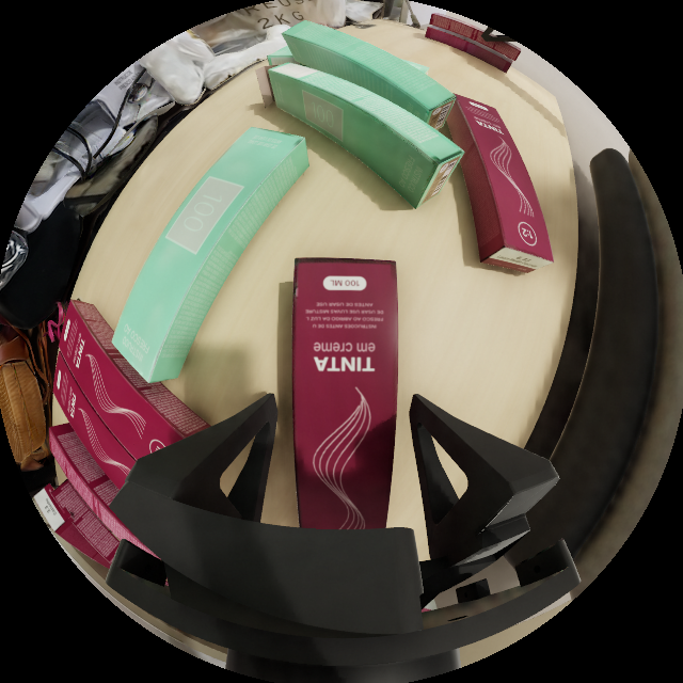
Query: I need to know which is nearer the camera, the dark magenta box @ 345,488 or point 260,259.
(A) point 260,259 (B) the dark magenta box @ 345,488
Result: (B)
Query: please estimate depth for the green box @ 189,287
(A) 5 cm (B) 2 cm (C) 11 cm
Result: (C)
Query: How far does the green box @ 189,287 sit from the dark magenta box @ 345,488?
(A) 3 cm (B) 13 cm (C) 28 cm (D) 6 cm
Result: (B)
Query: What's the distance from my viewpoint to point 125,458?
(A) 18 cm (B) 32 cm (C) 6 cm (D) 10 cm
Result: (D)
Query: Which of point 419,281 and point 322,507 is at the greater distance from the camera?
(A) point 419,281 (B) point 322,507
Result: (A)
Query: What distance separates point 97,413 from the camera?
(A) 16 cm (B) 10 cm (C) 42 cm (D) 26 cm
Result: (B)
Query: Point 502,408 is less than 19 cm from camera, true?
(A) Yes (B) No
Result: (A)
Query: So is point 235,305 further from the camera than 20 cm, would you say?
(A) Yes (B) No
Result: (B)
